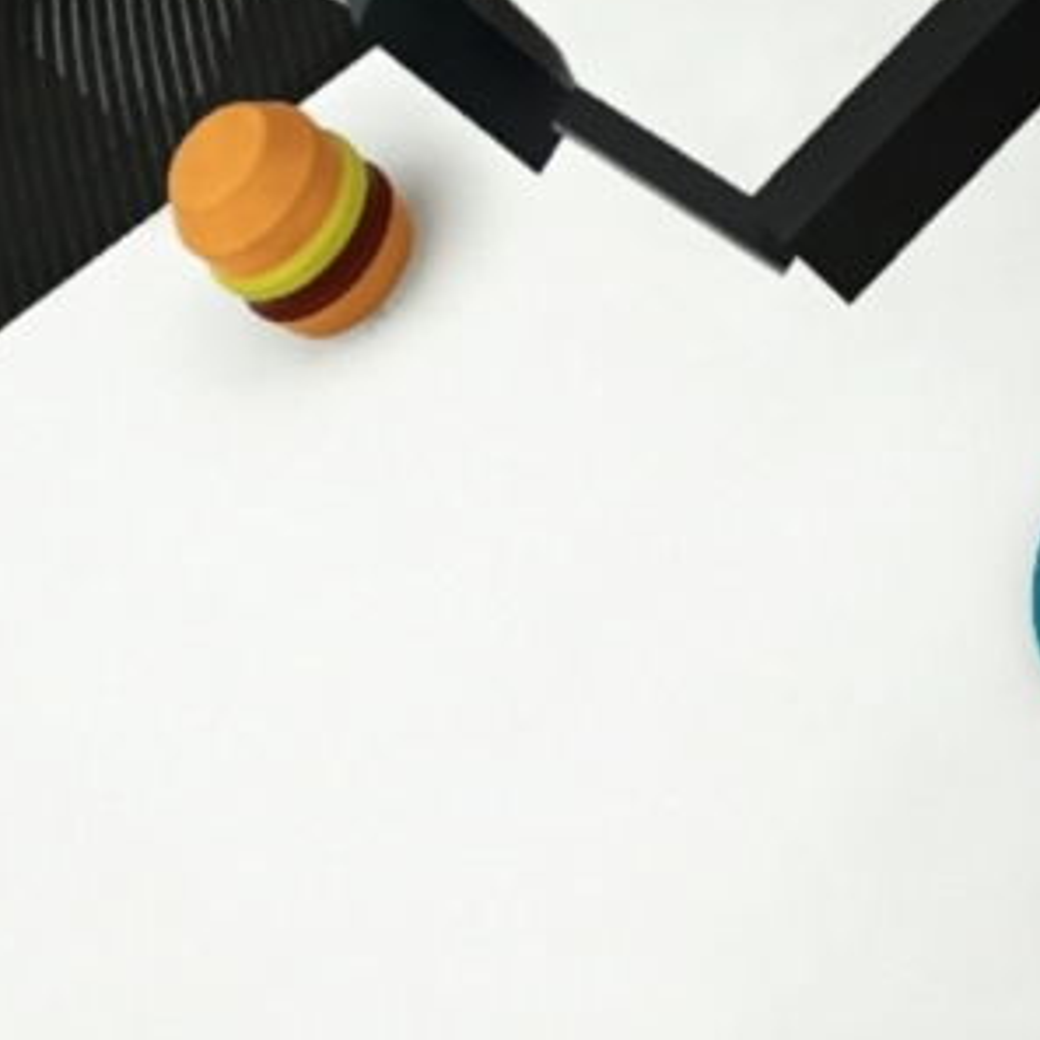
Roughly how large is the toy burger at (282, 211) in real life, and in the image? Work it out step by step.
Real span ~ 7.1 cm
Edge pixels: (192, 131), (383, 301)
Span in pixels = sqrt((383 - 192)**2 + (301 - 131)**2) = 256 px
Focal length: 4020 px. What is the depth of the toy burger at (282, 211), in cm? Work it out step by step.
Distance = focal length * real span / span in pixels = 4020 * 7.1 / 256 = 111.5 cm
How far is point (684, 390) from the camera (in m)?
1.023
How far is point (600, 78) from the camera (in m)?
1.108
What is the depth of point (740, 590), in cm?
97.5
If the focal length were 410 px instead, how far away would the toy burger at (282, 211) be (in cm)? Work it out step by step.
Distance = focal length * real span / span in pixels = 410 * 7.1 / 256 = 11.4 cm
